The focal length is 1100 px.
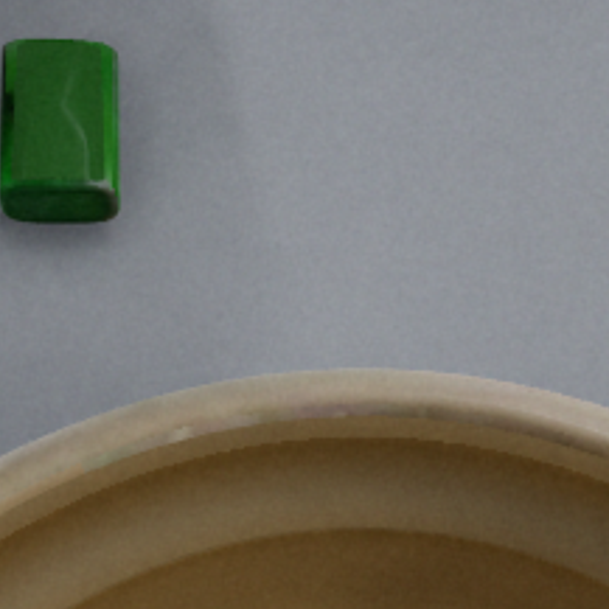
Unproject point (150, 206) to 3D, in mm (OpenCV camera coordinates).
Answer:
(-33, -21, 236)

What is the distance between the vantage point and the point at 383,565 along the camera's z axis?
11.6cm

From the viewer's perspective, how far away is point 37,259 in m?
0.226

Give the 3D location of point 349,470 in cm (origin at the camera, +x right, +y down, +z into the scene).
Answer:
(0.4, 1.5, 9.9)

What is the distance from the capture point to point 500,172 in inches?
10.06

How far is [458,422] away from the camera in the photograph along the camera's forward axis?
0.073 metres

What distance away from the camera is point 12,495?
7.0 cm

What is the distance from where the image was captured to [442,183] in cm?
25.1

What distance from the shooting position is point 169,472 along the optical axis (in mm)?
96

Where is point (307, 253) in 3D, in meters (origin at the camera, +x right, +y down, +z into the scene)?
(0.001, -0.011, 0.236)

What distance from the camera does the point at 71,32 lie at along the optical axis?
258mm

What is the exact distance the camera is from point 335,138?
253 mm
